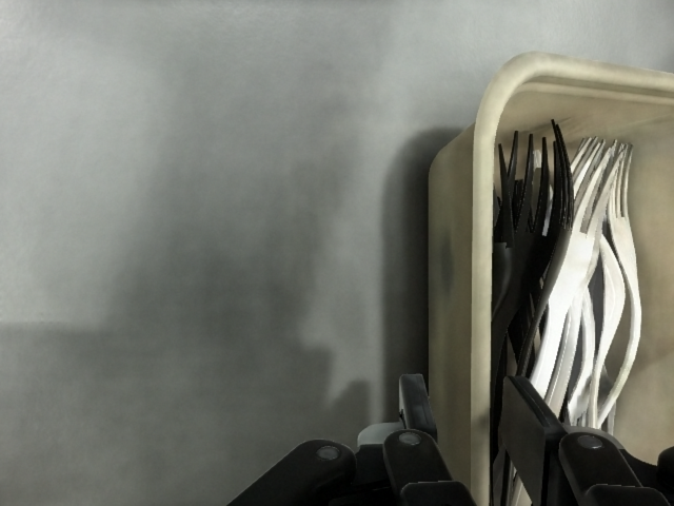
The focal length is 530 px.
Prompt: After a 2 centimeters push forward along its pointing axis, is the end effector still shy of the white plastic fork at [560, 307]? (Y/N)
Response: Y

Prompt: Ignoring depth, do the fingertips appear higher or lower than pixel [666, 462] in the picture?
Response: higher

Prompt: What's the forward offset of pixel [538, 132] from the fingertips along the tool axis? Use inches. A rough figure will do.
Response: 2 inches

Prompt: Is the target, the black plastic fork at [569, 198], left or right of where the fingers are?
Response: right

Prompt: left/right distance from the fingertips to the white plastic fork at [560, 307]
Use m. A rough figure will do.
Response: right by 0.05 meters

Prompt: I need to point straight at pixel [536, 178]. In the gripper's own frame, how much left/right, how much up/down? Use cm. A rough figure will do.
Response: right by 4 centimeters, up by 7 centimeters

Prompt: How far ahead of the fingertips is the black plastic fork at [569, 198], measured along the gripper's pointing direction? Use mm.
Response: 38 millimeters

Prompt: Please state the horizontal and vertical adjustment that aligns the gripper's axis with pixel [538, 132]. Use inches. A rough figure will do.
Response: right by 1 inch, up by 3 inches

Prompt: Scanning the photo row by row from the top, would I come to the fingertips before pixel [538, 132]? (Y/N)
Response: N

